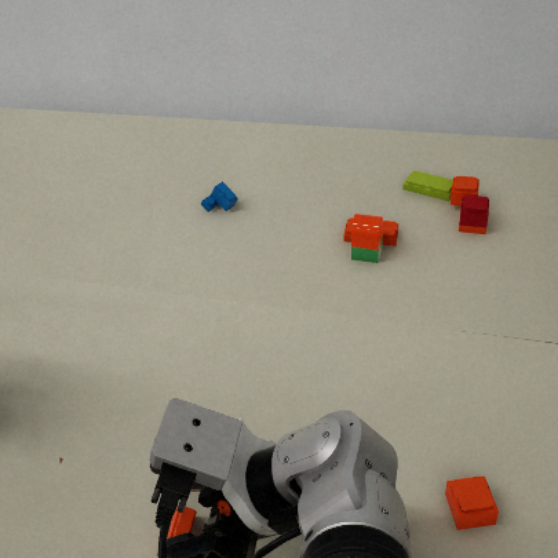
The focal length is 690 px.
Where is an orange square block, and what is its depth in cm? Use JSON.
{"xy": [466, 500], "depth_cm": 54.0}
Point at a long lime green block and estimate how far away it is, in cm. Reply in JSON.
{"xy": [422, 179], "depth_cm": 89.6}
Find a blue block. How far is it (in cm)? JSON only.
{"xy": [228, 197], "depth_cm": 89.2}
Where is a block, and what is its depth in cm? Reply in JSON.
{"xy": [462, 192], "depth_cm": 84.0}
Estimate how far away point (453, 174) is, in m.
0.923
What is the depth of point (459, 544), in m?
0.539
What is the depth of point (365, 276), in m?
0.787
